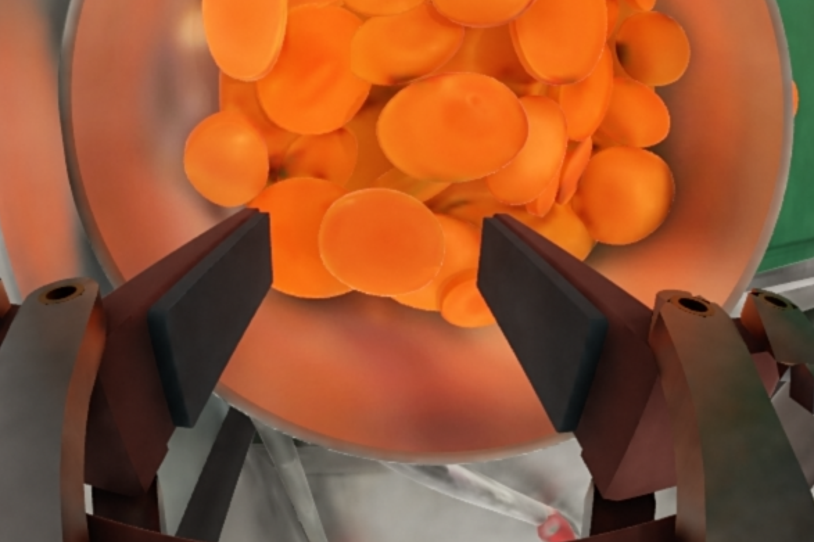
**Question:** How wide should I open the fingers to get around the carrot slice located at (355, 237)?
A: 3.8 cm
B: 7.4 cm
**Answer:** A

